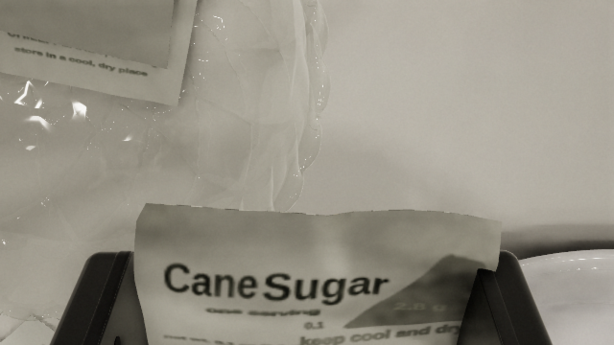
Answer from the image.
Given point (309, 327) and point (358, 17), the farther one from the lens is point (358, 17).
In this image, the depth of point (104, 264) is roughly 9.1 cm.
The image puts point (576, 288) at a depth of 21.8 cm.
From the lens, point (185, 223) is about 9.0 cm away.
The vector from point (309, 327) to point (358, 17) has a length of 10.5 cm.
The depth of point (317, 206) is 21.3 cm.
